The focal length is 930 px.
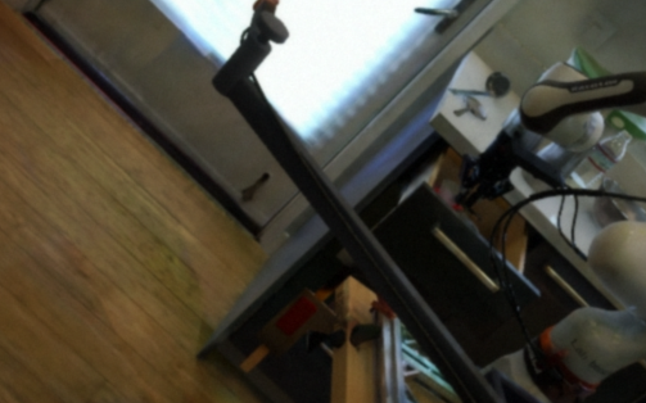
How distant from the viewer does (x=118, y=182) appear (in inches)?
104.01

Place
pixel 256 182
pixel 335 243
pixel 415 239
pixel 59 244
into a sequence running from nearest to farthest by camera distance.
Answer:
1. pixel 415 239
2. pixel 335 243
3. pixel 59 244
4. pixel 256 182

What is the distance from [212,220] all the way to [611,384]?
4.234 ft

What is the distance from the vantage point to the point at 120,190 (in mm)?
2622

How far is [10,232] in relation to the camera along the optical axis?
2216mm

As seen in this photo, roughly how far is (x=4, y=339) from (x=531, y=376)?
1143mm

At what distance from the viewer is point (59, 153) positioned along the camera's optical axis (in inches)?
100.25

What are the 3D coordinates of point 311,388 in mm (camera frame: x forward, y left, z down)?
(2324, 29, 467)

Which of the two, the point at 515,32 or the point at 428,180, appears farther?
the point at 515,32

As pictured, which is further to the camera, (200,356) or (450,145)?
(200,356)

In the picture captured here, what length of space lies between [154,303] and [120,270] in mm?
124

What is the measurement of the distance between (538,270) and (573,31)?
754mm

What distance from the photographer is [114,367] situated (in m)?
2.157

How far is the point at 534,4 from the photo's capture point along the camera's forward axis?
245.7 cm

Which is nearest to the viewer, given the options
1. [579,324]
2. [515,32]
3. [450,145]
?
[579,324]

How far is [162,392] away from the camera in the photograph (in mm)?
2209

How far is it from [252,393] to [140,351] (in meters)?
0.342

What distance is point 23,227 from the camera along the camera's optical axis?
2.257 m

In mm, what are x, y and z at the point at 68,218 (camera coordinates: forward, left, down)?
(2392, 652, 44)

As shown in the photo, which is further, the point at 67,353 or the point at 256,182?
the point at 256,182

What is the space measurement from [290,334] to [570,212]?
34.90 inches

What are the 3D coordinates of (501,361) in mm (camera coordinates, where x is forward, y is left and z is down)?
(1492, -287, 257)

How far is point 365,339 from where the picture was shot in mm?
1464
